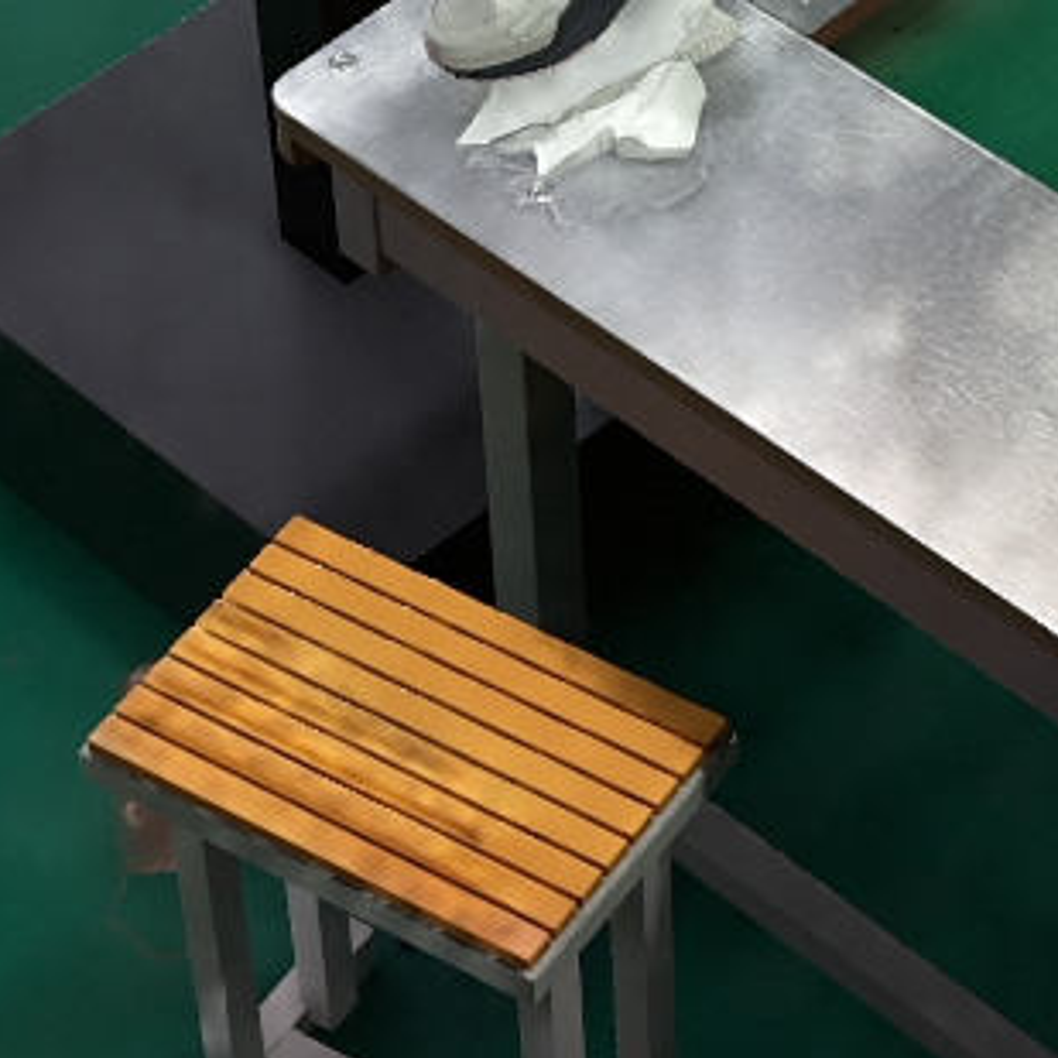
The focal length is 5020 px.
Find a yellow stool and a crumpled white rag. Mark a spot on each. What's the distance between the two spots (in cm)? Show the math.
Yellow stool: pixel (340, 652), depth ≈ 348.4 cm
Crumpled white rag: pixel (652, 107), depth ≈ 341.2 cm
Gap across the image ≈ 42.9 cm
Depth gap = 348.4 − 341.2 = 7.2 cm
Distance = √(gap across the image² + depth gap²) = √(42.9² + 7.2²) = 43.5 cm
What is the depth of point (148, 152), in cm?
420.1
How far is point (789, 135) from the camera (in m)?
3.425
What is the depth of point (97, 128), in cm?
422.1
